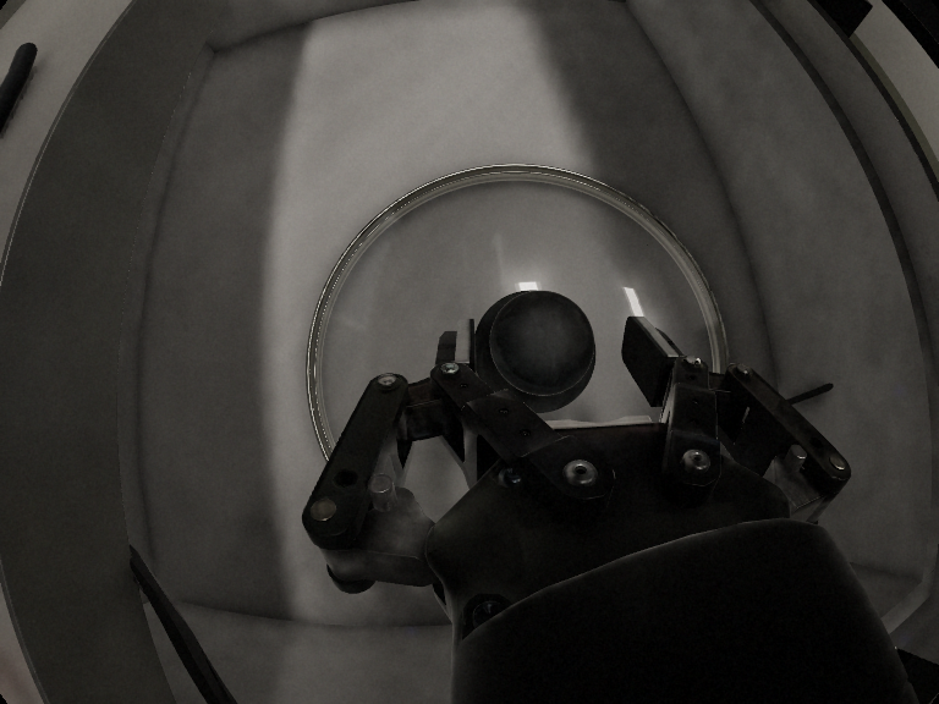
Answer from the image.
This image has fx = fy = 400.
Prompt: Left/right offset of pixel (x=608, y=131) with respect to the end effector, in cm? Reply in plain English.
Response: Around 6.8 centimetres to the right.

Prompt: Which horizontal and vertical shift centers the end effector on pixel (x=754, y=70), in cm? Reply in plain English.
Response: Slide 15.3 centimetres to the right and 15.3 centimetres up.

Prompt: Tell me the distance between the camera and pixel (x=754, y=70). Use cm. Reply in plain English.
Response: It's roughly 16.8 centimetres from the lens.

Prompt: How far apart are the jaw tips and pixel (x=525, y=109), in cm? Reply in plain English.
Response: approx 19.0 centimetres

Prompt: Homework: in the wrist camera image, how far above or below the gripper axis is pixel (x=608, y=131), in cm? Reply in plain English.
Response: Jog 9.3 centimetres up.

Prompt: How far into the scene is pixel (x=608, y=131), counting from the camera, in cm? Reply in plain English.
Response: Looks like 25.1 centimetres.

